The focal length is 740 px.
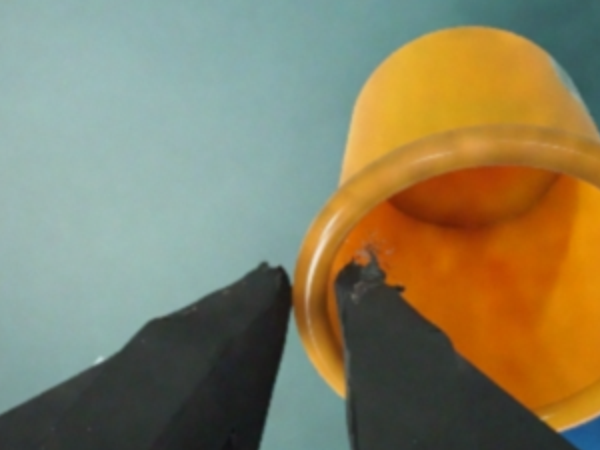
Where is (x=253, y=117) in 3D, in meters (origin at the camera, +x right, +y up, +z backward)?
(-0.013, 0.030, -0.206)

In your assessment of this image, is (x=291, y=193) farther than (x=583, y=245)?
Yes

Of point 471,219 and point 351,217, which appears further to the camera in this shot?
point 471,219

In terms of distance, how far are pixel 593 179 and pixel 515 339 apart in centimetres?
5.1

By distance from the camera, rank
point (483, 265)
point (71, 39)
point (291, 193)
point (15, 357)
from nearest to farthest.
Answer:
point (483, 265) → point (71, 39) → point (291, 193) → point (15, 357)

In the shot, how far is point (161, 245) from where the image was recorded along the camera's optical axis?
23.6 centimetres

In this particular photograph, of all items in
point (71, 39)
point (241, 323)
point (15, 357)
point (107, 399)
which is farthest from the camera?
point (15, 357)

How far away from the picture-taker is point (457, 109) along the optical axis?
0.110m

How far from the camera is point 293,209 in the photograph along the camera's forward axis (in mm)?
223

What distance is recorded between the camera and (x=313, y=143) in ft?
0.685

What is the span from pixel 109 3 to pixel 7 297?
4.43 inches

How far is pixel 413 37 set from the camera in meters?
0.187

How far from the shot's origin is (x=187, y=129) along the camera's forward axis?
0.210m

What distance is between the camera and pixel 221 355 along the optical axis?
8.3 cm

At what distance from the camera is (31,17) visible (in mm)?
195

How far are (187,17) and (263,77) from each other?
2.4cm

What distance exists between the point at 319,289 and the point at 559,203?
0.069m

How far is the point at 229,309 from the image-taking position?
9.9cm

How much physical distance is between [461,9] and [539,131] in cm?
9.8

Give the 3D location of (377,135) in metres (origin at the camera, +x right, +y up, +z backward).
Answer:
(0.012, 0.015, -0.119)

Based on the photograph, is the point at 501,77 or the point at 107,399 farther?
the point at 501,77

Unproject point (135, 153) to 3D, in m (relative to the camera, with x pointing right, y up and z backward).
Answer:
(-0.046, 0.021, -0.217)

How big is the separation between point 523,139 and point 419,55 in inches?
1.89
